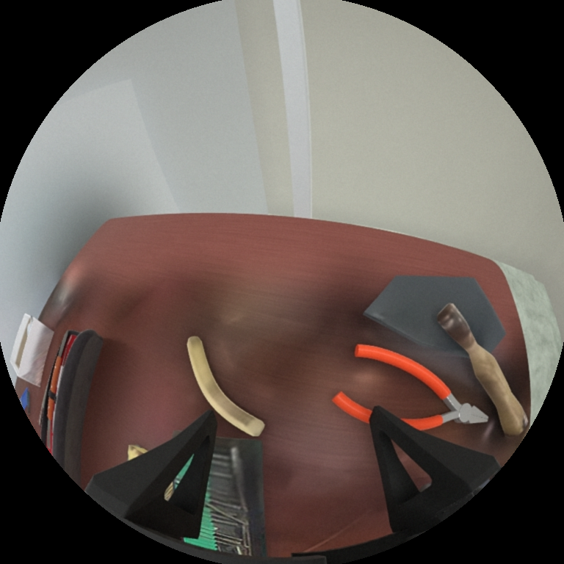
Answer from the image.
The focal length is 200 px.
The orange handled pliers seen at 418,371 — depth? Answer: About 104 millimeters
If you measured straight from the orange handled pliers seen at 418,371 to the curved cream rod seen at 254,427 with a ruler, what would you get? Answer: About 113 millimeters
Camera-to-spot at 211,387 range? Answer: About 112 millimeters
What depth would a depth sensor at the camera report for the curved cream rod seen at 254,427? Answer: About 95 millimeters
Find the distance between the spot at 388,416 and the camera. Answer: About 73 millimeters
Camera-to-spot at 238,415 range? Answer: About 100 millimeters
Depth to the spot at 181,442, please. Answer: About 55 millimeters
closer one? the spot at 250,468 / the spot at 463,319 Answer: The spot at 250,468
